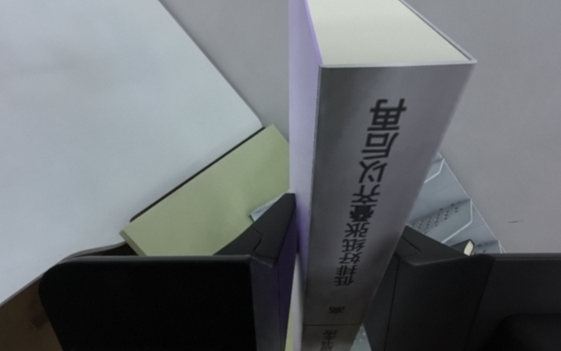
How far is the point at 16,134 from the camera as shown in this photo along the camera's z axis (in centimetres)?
31.7

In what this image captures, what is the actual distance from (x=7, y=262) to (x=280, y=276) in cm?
32.1

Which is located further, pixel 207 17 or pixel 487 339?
pixel 207 17

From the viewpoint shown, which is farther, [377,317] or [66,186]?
[66,186]

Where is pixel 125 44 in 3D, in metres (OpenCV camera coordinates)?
(-0.257, -0.217, 0.486)

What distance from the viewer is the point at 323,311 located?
0.211 feet

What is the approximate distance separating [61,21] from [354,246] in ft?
1.81

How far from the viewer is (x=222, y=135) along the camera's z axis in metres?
0.54

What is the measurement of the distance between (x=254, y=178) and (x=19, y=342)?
766mm

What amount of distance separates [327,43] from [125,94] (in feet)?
1.58

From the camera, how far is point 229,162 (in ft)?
1.61

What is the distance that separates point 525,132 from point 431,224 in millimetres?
211

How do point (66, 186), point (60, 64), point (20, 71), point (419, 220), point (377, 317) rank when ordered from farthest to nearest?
point (419, 220), point (60, 64), point (20, 71), point (66, 186), point (377, 317)

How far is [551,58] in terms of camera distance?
42.2cm

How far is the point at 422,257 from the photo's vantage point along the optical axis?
5.9 centimetres

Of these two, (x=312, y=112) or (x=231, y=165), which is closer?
(x=312, y=112)

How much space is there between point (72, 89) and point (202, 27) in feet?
1.07

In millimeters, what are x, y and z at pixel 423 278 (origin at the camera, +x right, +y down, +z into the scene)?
(25, 18, 51)

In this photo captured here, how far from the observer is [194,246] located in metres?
0.38

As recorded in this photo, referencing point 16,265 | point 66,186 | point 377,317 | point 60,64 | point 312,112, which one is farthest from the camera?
point 60,64

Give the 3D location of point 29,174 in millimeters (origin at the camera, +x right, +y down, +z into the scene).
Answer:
(-263, -1, 308)

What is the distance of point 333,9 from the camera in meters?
0.04

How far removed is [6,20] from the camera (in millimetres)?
370
